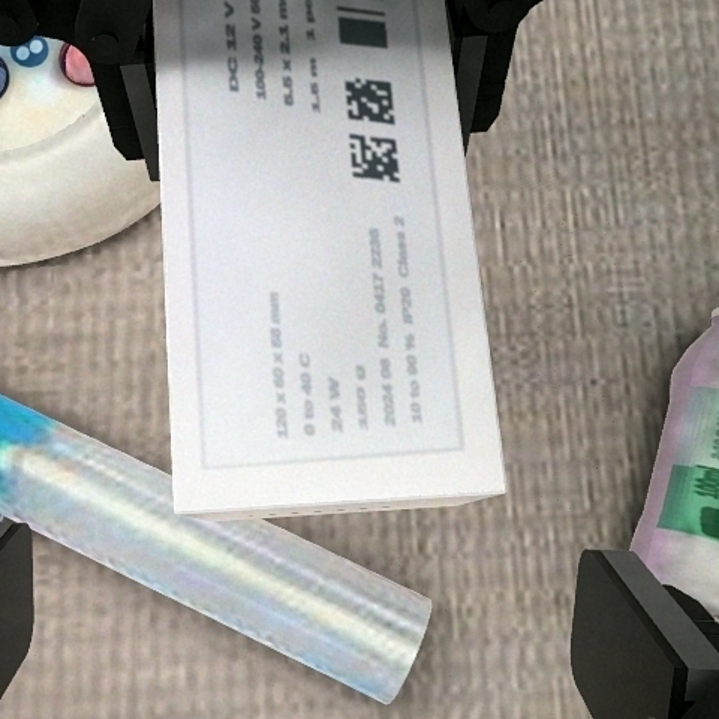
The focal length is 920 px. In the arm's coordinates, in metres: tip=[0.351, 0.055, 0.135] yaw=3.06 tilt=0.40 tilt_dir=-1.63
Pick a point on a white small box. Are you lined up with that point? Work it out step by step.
White small box: pixel (268, 232)
Going straight down, the gripper lands at: (306, 558)
Offset right in the picture: about -0.009 m
Offset up in the picture: about 0.064 m
Picture right, in the arm's axes = (cos(yaw), sin(yaw)) = (cos(3.06), sin(3.06)) = (-0.997, 0.082)
Picture up, in the arm's axes = (-sin(yaw), cos(yaw)) = (-0.082, -0.997)
Move = offset right * picture right + offset up * picture up = -0.009 * (-0.997, 0.082) + 0.064 * (-0.082, -0.997) = (0.004, -0.065) m
New position = tip + move = (0.351, 0.055) + (0.004, -0.065) = (0.355, -0.010) m
Distance to move = sqrt(0.004^2 + (-0.065)^2) = 0.065 m
Lined up (within 0.02 m)? 0.065 >= 0.02, so no
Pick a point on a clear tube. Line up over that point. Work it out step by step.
Clear tube: pixel (12, 480)
Going straight down, the gripper lands at: (306, 558)
Offset right in the picture: about -0.113 m
Offset up in the picture: about 0.024 m
Picture right, in the arm's axes = (cos(yaw), sin(yaw)) = (cos(3.06), sin(3.06)) = (-0.997, 0.082)
Picture up, in the arm's axes = (-sin(yaw), cos(yaw)) = (-0.082, -0.997)
Move = offset right * picture right + offset up * picture up = -0.113 * (-0.997, 0.082) + 0.024 * (-0.082, -0.997) = (0.111, -0.033) m
New position = tip + move = (0.351, 0.055) + (0.111, -0.033) = (0.462, 0.022) m
Distance to move = sqrt(0.111^2 + (-0.033)^2) = 0.116 m
Lined up to begin with (within 0.02 m)? 0.116 >= 0.02, so no
